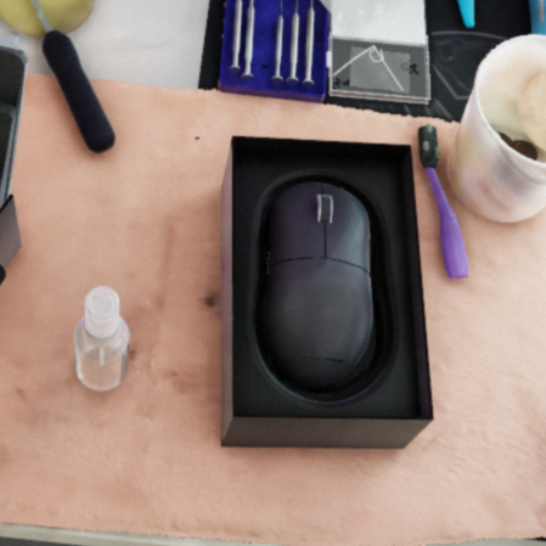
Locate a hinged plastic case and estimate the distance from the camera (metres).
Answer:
(365,78), 0.760 metres

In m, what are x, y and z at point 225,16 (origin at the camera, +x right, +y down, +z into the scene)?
(-0.033, -0.176, 0.759)

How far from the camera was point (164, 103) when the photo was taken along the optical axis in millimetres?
737

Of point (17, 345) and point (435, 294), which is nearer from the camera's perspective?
point (17, 345)

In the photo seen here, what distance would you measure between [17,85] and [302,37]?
38.2cm

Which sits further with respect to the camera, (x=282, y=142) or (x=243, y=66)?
(x=243, y=66)

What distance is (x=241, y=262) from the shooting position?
0.65 metres

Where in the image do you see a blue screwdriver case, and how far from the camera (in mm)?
(264, 18), 773 mm

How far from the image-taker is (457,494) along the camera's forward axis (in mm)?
664

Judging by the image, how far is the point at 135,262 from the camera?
69.2 centimetres

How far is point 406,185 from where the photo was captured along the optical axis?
675mm

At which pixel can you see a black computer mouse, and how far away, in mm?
(311,268), 626 mm

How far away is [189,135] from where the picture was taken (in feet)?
2.40

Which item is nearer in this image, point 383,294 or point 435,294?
point 383,294

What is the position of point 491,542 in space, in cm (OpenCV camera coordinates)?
(12.7, 15.6, 66.0)

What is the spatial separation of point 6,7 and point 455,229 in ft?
1.09

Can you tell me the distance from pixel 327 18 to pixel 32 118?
214 millimetres

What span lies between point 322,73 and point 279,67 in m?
0.03

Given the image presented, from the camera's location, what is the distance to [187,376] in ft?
2.19

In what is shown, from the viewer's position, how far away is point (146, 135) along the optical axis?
2.382 ft
